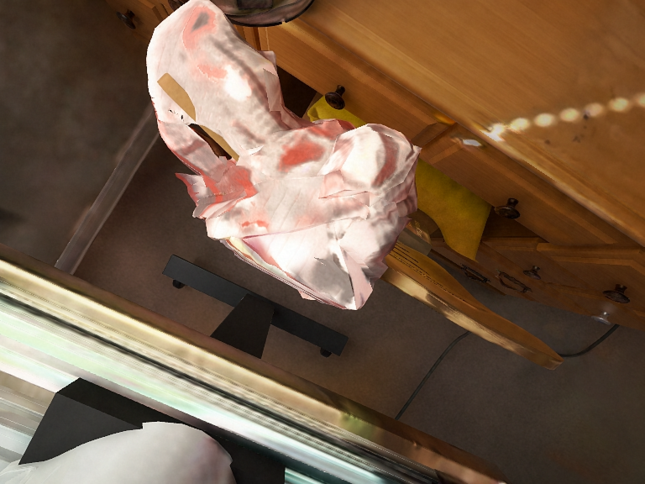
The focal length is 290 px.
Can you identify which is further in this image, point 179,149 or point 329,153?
point 179,149

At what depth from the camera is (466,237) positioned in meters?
0.546

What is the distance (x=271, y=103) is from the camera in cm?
19.7

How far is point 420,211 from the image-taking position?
614 mm

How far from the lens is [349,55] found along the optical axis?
30.1 cm

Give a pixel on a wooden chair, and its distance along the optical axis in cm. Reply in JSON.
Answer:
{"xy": [415, 281], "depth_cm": 21.4}

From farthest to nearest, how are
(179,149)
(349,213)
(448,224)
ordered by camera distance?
(448,224) → (179,149) → (349,213)

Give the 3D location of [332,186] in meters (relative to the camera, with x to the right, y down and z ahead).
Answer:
(0.006, -0.033, 0.168)

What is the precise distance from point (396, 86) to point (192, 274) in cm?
75.5

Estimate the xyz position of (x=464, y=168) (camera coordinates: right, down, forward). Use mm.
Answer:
(183, -95, 369)

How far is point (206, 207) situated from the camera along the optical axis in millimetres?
254

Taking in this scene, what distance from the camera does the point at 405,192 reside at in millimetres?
173

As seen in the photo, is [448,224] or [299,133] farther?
[448,224]

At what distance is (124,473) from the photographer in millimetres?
165

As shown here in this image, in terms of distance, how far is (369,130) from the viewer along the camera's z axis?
0.597ft

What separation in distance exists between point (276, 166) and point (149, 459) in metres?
0.198

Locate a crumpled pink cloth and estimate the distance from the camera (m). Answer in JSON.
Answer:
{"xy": [322, 193], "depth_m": 0.177}

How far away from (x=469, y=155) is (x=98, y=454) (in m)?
0.424

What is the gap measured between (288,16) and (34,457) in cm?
37.6
